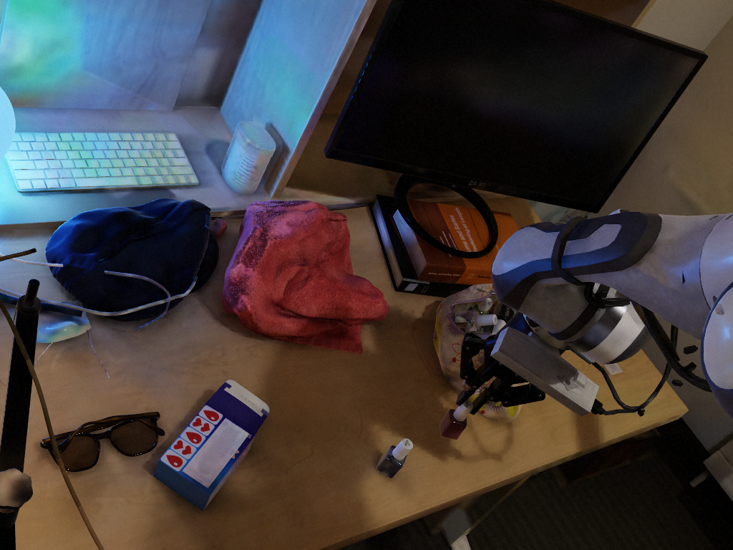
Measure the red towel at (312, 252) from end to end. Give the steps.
True size ≈ 20.6 cm
Endpoints: (298, 343), (320, 204)
Size in the image = √((320 − 298)² + (343 − 204)²) = 141 px
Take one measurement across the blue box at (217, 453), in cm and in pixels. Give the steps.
True size ≈ 3.5 cm
Endpoints: (204, 444), (228, 461)
Size in the image = √((228 − 204)² + (461 − 444)²) = 29 px
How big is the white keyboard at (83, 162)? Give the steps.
True size ≈ 27.7 cm
Endpoints: (6, 162), (189, 162)
Size in the image = 189 − 6 = 183 px
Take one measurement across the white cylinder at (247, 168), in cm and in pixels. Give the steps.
True size ≈ 7.1 cm
Endpoints: (224, 157), (262, 175)
Size in the image = √((262 − 224)² + (175 − 157)²) = 42 px
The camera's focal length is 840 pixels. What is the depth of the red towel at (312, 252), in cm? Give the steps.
Depth = focal length × true size / size in the image = 840 × 20.6 / 141 = 122.7 cm
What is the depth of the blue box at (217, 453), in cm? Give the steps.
Depth = focal length × true size / size in the image = 840 × 3.5 / 29 = 101.4 cm
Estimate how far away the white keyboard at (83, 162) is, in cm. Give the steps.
Depth = focal length × true size / size in the image = 840 × 27.7 / 183 = 127.1 cm
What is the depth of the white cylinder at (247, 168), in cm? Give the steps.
Depth = focal length × true size / size in the image = 840 × 7.1 / 42 = 142.0 cm
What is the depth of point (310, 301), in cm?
119.4
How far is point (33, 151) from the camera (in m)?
1.22
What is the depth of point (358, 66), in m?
1.58
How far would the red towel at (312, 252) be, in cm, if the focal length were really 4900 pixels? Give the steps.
Depth = focal length × true size / size in the image = 4900 × 20.6 / 141 = 715.9 cm
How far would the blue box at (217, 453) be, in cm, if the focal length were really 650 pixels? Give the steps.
Depth = focal length × true size / size in the image = 650 × 3.5 / 29 = 78.4 cm
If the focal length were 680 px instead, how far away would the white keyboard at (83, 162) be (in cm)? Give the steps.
Depth = focal length × true size / size in the image = 680 × 27.7 / 183 = 102.9 cm
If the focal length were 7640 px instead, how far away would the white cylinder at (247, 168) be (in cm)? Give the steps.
Depth = focal length × true size / size in the image = 7640 × 7.1 / 42 = 1291.5 cm
